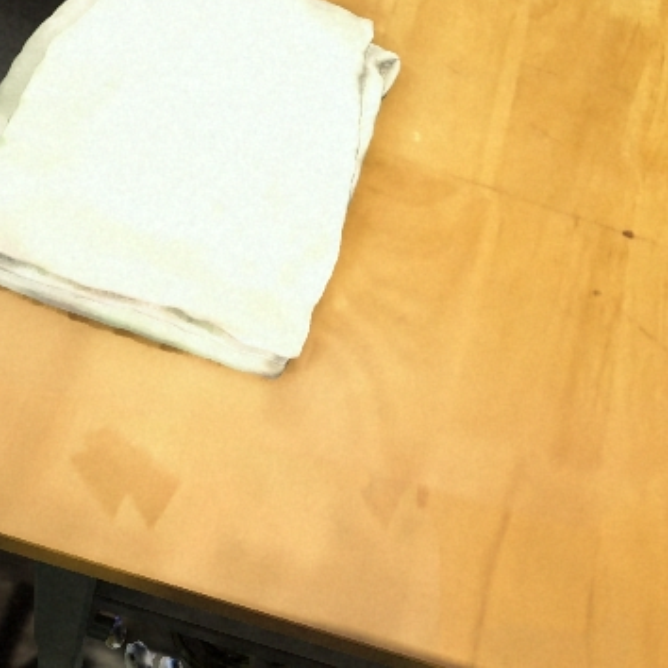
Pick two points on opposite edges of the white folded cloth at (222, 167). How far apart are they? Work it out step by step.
Real size ≈ 17.2 cm
Opposite edges: (3, 81), (344, 215)
Size in pixels = √((344 − 3)² + (215 − 81)²) = 366 px
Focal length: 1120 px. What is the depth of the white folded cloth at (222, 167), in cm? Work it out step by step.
Depth = focal length × real size ÷ size in pixels = 1120 × 17.2 ÷ 366 = 52.6 cm
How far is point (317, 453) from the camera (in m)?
0.475
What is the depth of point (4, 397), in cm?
45.7
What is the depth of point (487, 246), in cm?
55.0
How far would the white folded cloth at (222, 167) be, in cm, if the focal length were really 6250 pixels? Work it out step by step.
Depth = focal length × real size ÷ size in pixels = 6250 × 17.2 ÷ 366 = 293.7 cm
